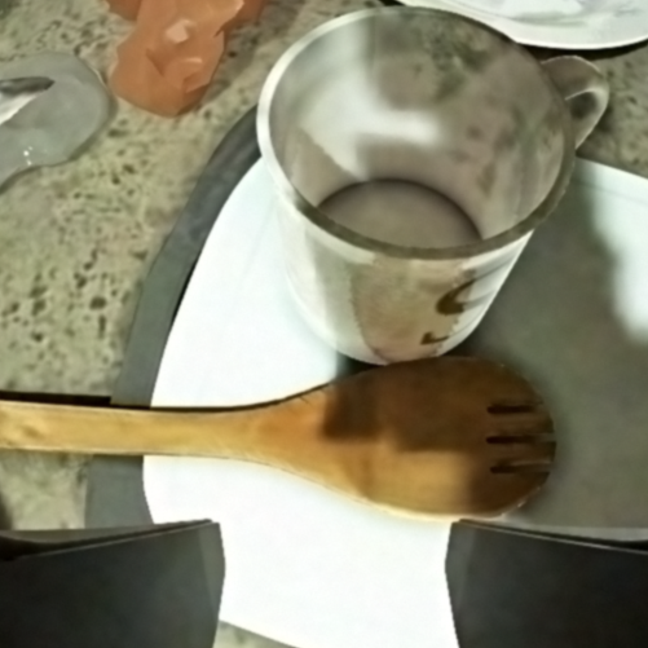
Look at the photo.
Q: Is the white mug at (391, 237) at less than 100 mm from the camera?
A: no
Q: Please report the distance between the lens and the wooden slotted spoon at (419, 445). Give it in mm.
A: 244 mm
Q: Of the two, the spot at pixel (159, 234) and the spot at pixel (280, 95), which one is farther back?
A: the spot at pixel (159, 234)
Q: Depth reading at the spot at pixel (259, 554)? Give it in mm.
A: 235 mm
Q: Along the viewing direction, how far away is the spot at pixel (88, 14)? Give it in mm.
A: 344 mm
